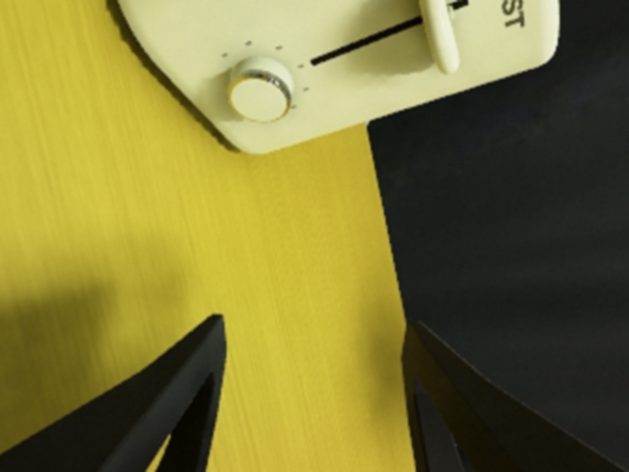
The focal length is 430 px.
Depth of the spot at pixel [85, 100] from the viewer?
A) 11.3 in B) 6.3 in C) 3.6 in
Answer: B) 6.3 in
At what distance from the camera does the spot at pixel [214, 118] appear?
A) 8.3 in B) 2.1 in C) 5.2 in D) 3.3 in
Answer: A) 8.3 in
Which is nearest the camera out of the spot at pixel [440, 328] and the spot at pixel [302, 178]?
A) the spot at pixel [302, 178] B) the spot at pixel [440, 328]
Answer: A) the spot at pixel [302, 178]
